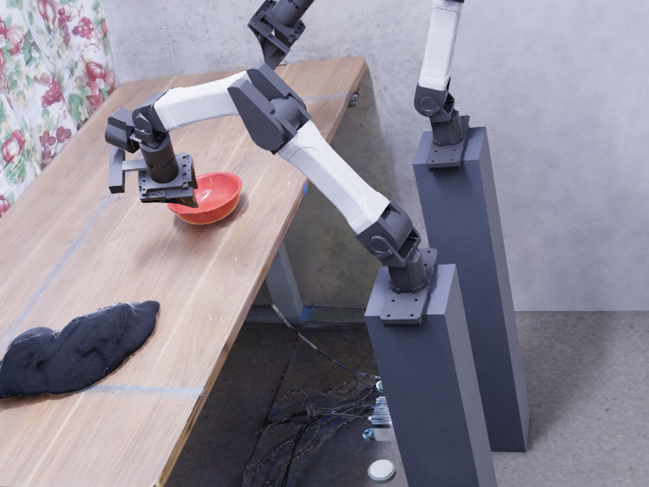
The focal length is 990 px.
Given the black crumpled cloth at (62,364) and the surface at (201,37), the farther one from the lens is the surface at (201,37).
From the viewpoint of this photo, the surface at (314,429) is 9.0 feet away.
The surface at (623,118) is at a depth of 8.2 feet.
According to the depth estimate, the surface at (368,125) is 8.9 feet from the camera.
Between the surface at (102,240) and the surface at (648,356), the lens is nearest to the surface at (102,240).
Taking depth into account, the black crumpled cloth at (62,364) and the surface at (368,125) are 4.3 feet apart.
